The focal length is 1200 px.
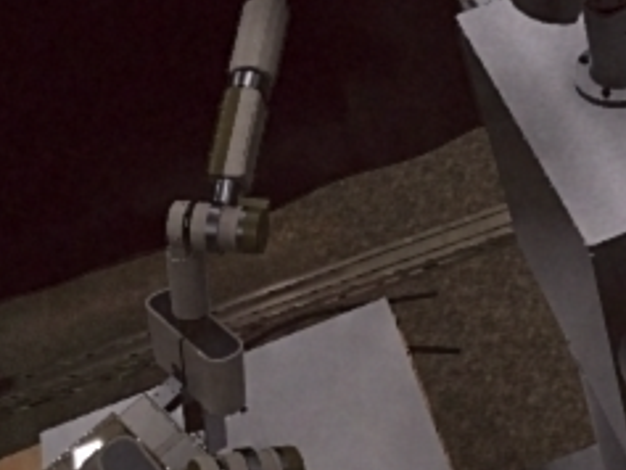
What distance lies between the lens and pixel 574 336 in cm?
95.7

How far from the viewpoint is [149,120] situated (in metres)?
2.460

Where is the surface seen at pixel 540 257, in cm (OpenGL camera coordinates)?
(18.6, -1.8, -97.7)

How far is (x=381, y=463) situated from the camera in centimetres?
145.0

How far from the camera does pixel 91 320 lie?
2615mm

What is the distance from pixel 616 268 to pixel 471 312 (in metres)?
1.579

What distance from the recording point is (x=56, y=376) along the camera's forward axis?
2481 mm

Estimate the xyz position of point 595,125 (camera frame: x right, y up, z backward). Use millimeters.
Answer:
(188, 73, -791)

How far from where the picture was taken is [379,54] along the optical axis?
2439 millimetres

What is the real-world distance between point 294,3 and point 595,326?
161.8 centimetres

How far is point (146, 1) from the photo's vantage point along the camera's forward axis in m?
2.259

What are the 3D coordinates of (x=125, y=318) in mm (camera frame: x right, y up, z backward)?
(-398, -176, -2588)

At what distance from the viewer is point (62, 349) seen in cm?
258.3

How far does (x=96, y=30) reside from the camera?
2.293 m
